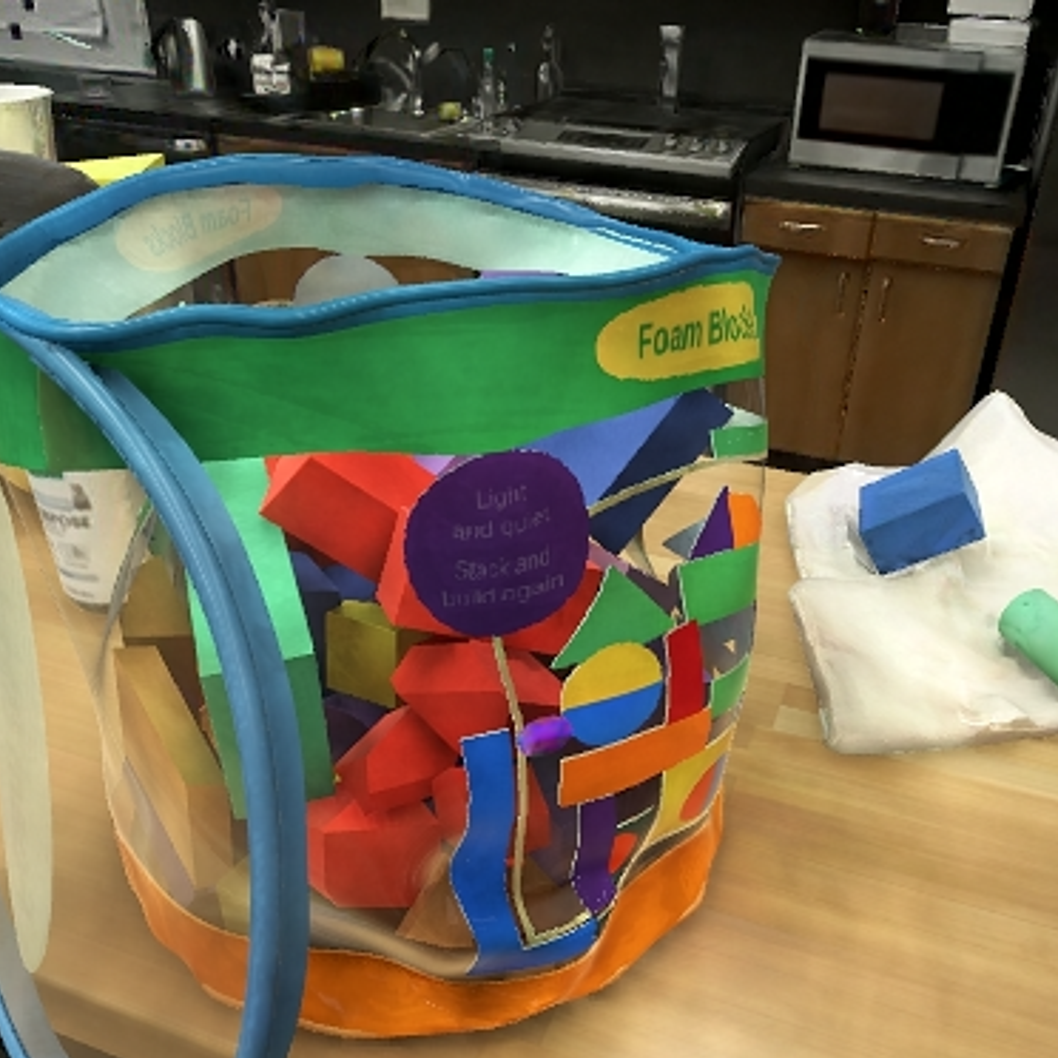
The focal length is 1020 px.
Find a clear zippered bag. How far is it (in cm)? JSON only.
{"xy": [223, 416], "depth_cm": 27.5}
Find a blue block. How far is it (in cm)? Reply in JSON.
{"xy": [908, 521], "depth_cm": 66.7}
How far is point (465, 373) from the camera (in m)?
0.28
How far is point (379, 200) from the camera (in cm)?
51.4
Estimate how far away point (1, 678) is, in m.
0.33
